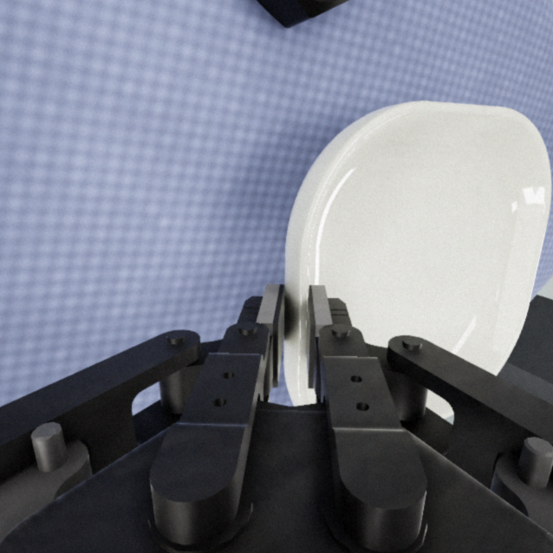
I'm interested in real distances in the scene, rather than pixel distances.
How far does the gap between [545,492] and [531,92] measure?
246 mm

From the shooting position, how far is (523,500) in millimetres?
70

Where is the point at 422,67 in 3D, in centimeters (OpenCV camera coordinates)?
(7.1, -10.1, 19.9)

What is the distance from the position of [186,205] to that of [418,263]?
11.0 centimetres

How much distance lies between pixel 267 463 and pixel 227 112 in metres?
0.133

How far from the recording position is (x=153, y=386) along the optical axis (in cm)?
18.0

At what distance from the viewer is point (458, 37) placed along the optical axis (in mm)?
204

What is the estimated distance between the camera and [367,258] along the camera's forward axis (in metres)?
0.179

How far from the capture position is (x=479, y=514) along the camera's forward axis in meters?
0.060

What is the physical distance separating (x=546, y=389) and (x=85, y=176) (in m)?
0.673

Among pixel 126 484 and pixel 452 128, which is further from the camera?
pixel 452 128

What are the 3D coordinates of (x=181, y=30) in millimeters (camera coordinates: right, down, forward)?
(-33, -86, 147)

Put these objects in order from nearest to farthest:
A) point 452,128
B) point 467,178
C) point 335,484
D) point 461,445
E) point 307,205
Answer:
point 335,484
point 461,445
point 307,205
point 452,128
point 467,178

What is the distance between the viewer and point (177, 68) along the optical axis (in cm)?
14.9

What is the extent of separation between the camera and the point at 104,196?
15.0 centimetres

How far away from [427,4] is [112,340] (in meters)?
0.204

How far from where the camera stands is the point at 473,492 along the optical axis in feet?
0.210

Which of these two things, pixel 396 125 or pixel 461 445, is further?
pixel 396 125

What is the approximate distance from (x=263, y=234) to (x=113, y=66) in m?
0.084

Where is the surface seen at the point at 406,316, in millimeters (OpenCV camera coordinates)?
(64, 20, 203)

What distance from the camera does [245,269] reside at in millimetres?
186

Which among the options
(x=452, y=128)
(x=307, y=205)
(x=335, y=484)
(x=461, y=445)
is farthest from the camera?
(x=452, y=128)

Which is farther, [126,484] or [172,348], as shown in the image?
[172,348]
